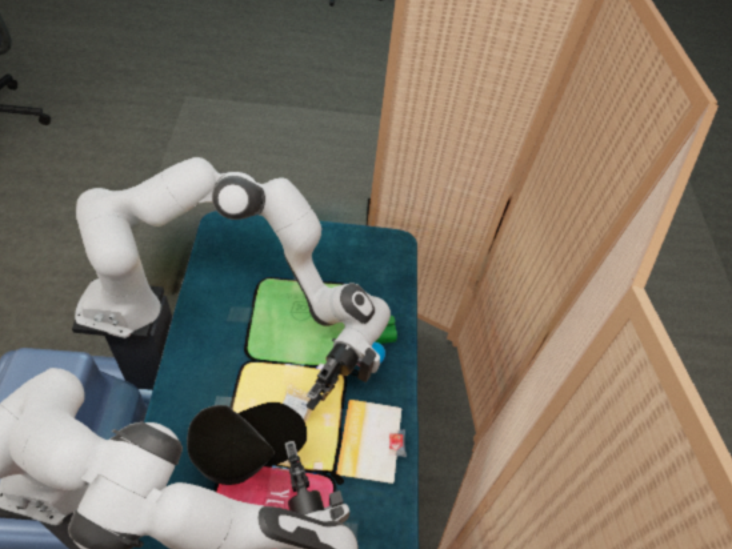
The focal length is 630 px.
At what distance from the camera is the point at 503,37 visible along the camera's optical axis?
1632mm

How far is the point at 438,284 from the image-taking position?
98.10 inches

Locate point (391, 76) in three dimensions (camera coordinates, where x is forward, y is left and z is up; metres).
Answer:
(1.907, -0.078, 0.604)

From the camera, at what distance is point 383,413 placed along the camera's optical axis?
5.506 feet

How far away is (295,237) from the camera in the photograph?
1549 mm

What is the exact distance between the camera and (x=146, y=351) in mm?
1849

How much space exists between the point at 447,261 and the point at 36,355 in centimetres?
138.6

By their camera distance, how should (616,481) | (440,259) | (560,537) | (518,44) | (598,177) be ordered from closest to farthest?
(616,481) → (560,537) → (598,177) → (518,44) → (440,259)

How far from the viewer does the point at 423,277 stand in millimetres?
2508

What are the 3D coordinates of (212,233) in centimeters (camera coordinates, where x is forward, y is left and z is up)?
(202.2, 49.0, 13.0)

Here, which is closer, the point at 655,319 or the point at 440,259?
the point at 655,319

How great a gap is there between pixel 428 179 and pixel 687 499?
5.047 feet

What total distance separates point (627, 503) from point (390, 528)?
801 mm

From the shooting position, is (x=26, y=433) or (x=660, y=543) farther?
(x=26, y=433)

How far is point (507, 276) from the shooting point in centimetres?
203.7

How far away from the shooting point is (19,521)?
1777 millimetres

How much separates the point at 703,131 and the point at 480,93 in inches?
34.32
